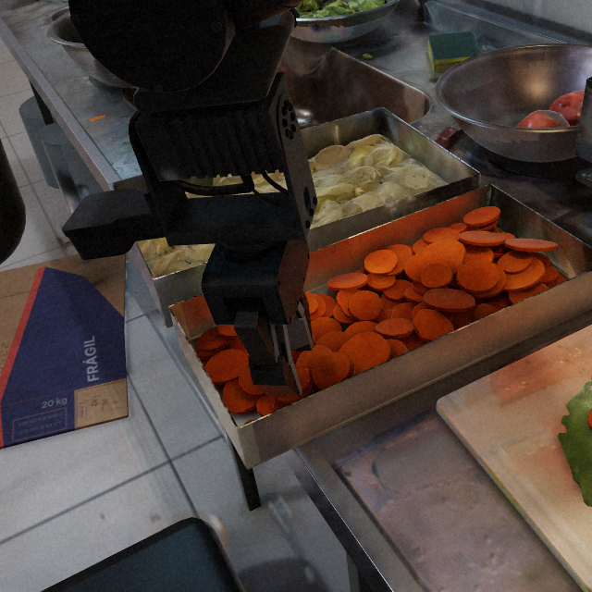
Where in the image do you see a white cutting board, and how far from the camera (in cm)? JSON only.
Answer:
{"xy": [505, 409], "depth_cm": 53.3}

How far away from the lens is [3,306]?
2.13 m

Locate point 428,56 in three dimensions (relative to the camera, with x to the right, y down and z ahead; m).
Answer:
(0.219, -0.395, 1.129)

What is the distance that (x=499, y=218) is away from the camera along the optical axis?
723 millimetres

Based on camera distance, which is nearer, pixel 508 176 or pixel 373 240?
pixel 373 240

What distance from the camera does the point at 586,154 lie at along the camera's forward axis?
69.1 cm

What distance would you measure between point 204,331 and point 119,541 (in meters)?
0.98

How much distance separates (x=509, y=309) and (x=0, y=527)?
135.6 cm

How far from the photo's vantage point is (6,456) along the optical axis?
167.0 cm

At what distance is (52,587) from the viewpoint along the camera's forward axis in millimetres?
1153

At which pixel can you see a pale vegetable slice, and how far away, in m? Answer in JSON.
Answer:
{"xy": [330, 159], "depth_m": 0.853}

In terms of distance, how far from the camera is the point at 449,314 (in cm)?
60.0

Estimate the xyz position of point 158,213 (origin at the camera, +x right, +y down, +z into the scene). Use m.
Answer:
(-0.090, -0.054, 0.447)

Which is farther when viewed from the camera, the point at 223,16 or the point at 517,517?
the point at 517,517

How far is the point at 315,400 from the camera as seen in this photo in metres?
0.52

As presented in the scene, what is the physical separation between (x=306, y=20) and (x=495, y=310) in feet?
2.42

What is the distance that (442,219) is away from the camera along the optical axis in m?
0.71

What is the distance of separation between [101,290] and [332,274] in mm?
1595

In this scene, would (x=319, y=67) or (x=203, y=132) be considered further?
(x=319, y=67)
